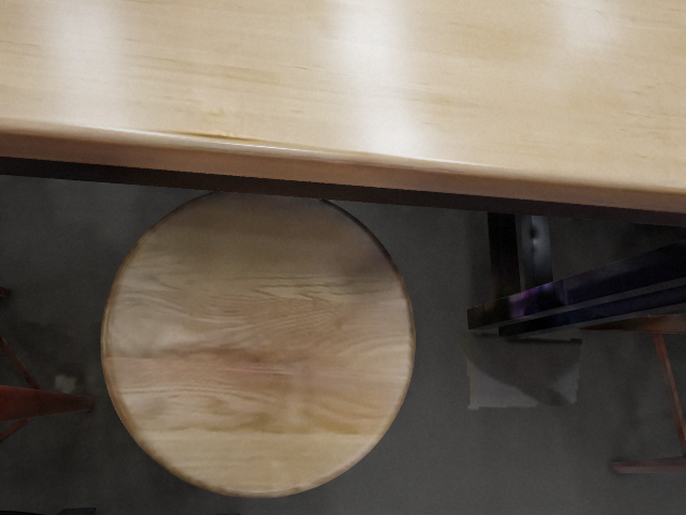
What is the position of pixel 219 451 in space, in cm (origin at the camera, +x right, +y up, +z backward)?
(-12.3, -19.2, -56.0)

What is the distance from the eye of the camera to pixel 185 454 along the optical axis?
1.812 ft

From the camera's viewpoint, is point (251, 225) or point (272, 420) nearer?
point (272, 420)

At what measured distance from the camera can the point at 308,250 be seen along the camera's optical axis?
62.9cm

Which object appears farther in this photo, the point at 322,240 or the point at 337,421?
the point at 322,240

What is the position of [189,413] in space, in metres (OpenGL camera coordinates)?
(-0.153, -0.155, -0.562)

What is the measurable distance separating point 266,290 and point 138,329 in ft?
0.443

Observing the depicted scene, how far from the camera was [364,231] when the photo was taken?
2.131 feet

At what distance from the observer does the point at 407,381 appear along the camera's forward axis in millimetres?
620

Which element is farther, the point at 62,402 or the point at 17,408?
the point at 62,402

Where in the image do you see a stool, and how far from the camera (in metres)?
(295, 333), 0.604 metres

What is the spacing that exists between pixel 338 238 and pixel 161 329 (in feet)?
0.701

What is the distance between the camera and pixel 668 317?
119.7 cm

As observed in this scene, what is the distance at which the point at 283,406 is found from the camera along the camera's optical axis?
1.915ft

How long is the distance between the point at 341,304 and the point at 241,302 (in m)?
0.109

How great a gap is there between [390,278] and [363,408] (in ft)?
0.481

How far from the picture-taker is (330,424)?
59.0 cm

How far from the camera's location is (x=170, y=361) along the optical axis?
0.569 metres
